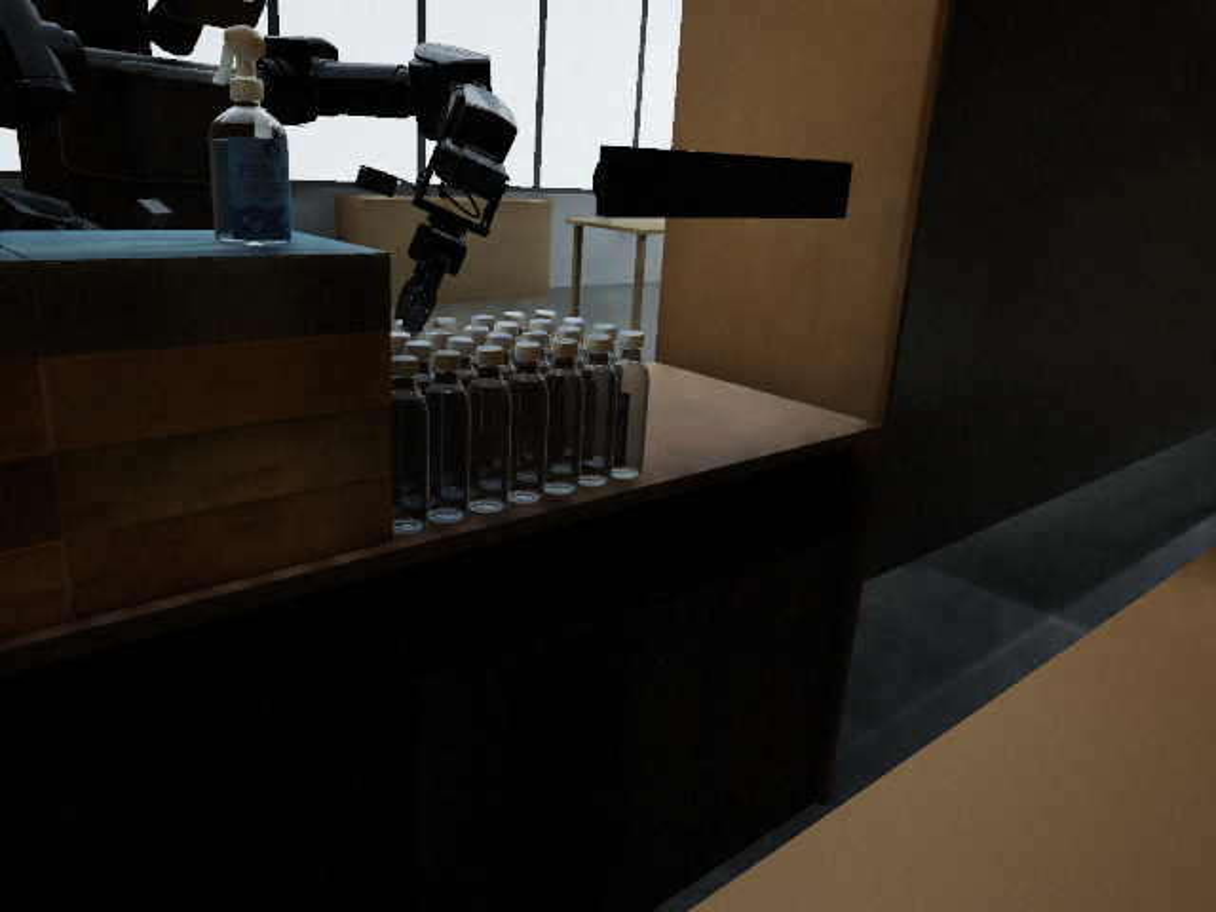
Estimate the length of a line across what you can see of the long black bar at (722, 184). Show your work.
True size: about 8.3 cm
Edges: (722, 154), (722, 218)
Size in the image = 218 - 154 = 64 px
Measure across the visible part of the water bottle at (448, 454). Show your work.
True size: about 20.6 cm
Edges: (445, 349), (451, 522)
Size in the image = sqrt((451 - 445)^2 + (522 - 349)^2) = 173 px
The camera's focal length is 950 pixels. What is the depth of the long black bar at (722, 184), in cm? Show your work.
Distance = focal length * true size / size in the image = 950 * 8.3 / 64 = 123.2 cm
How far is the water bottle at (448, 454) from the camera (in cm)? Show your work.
Distance = focal length * true size / size in the image = 950 * 20.6 / 173 = 113.1 cm
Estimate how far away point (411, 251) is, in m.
1.260
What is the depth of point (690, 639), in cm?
151.6
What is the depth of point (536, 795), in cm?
136.4
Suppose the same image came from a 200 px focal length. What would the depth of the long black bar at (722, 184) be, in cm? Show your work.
Distance = focal length * true size / size in the image = 200 * 8.3 / 64 = 25.9 cm
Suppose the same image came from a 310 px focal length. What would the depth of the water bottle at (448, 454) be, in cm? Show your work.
Distance = focal length * true size / size in the image = 310 * 20.6 / 173 = 36.9 cm
